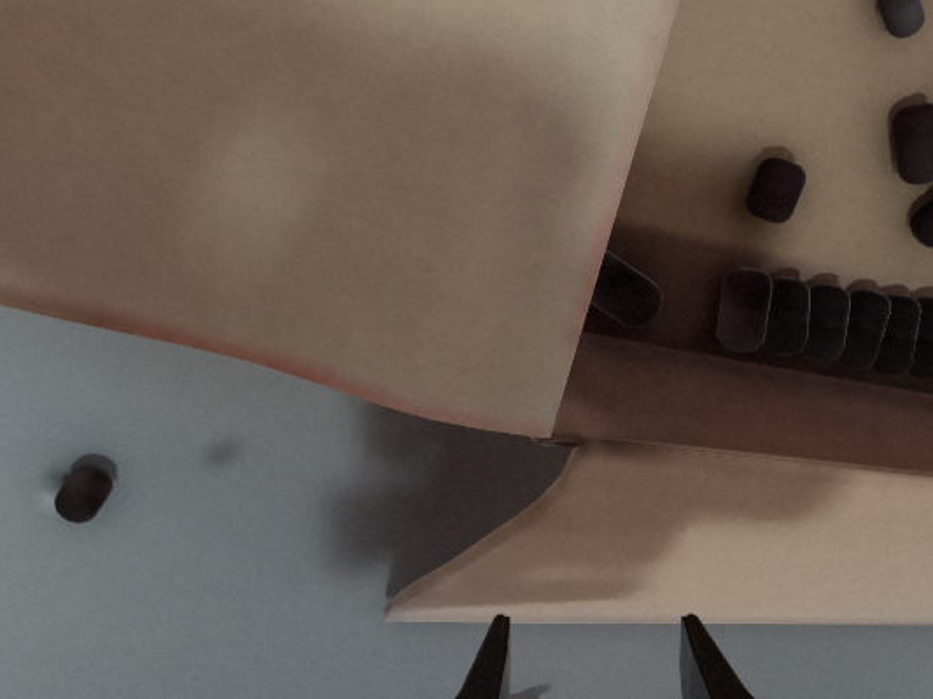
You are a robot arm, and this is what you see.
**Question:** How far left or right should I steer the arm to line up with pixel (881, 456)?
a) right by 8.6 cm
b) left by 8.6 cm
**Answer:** a)

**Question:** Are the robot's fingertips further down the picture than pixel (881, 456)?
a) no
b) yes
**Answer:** b)

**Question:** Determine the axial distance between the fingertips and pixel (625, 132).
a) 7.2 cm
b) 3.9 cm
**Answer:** b)

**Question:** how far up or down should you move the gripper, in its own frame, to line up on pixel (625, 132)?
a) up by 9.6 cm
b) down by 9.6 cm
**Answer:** a)

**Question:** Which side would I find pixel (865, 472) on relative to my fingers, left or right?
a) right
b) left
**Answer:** a)

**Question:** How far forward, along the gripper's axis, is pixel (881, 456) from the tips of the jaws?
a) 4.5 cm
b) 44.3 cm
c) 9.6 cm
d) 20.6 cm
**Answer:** c)

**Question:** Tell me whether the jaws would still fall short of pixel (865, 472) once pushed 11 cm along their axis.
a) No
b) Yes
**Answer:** a)

